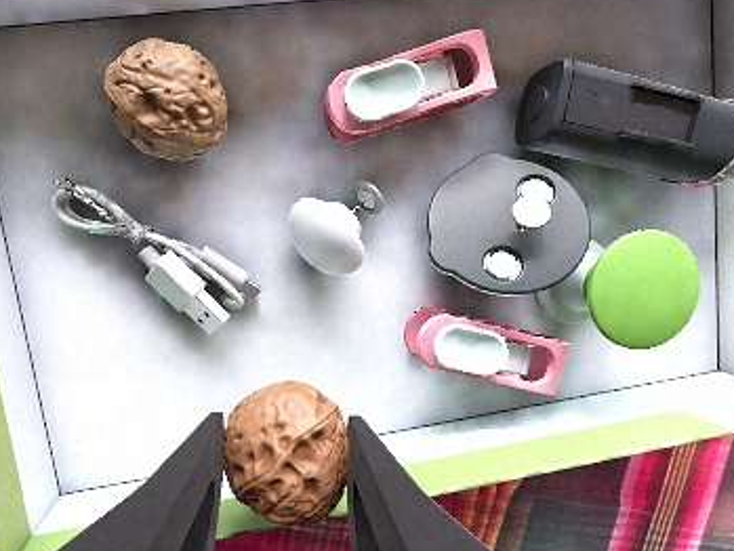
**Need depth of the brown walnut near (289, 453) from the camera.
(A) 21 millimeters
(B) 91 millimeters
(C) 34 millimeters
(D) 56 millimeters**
(B) 91 millimeters

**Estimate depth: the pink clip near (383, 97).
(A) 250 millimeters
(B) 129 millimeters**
(B) 129 millimeters

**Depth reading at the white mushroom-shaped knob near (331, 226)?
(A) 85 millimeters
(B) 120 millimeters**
(B) 120 millimeters

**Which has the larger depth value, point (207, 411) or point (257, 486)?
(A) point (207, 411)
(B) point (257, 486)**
(A) point (207, 411)

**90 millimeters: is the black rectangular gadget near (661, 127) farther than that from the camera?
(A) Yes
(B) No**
(A) Yes

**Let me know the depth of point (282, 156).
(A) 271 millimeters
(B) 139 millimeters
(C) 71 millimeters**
(B) 139 millimeters

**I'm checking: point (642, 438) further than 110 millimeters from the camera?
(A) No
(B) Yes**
(B) Yes

